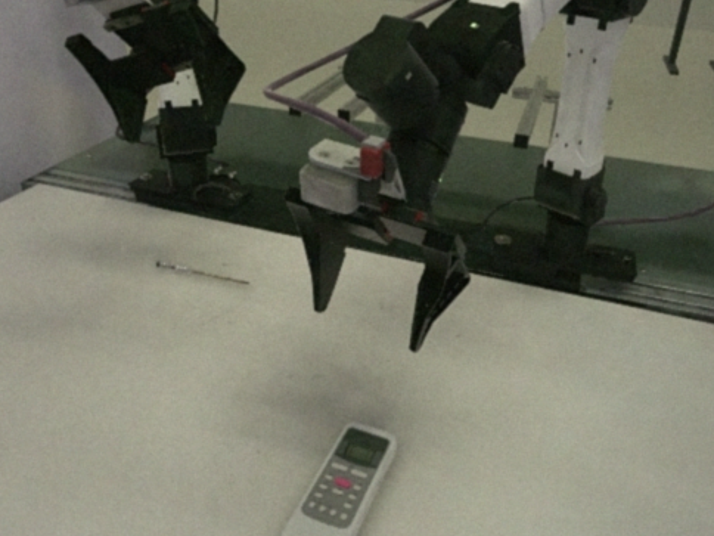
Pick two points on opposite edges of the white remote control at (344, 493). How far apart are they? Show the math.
Physical size ~ 5.5 cm
Endpoints: (313, 478), (369, 506)
Size in pixels = sqrt((369 - 313)**2 + (506 - 478)**2) = 63 px
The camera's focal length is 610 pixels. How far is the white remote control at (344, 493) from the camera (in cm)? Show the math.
Depth = focal length * physical size / size in pixels = 610 * 5.5 / 63 = 53.3 cm
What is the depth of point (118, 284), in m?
0.80
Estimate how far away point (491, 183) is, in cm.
113.4
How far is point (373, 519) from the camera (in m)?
0.52
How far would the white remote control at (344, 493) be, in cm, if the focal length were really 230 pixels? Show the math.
Depth = focal length * physical size / size in pixels = 230 * 5.5 / 63 = 20.1 cm
